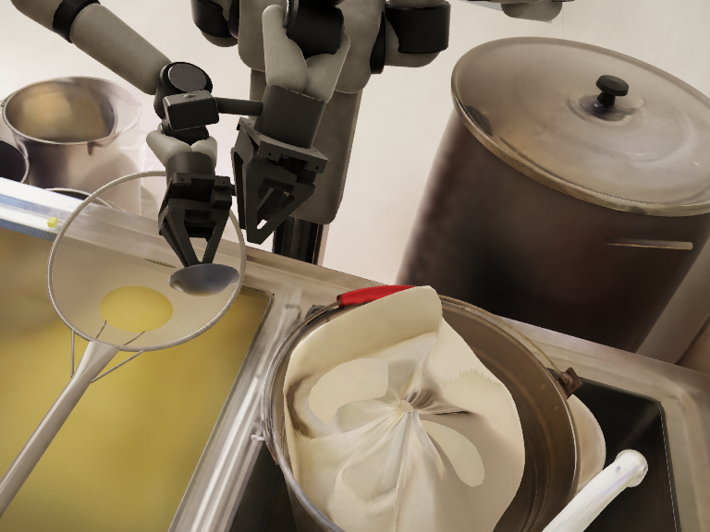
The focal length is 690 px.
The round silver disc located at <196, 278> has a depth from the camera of 0.730 m.
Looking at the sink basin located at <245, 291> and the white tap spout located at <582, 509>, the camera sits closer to the white tap spout.
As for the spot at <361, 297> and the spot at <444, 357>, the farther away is the spot at <361, 297>.
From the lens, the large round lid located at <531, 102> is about 0.986 m away.
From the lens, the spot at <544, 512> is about 0.680 m away.
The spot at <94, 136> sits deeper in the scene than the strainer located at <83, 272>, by 1.089 m.
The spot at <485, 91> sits 1.006 m from the camera.
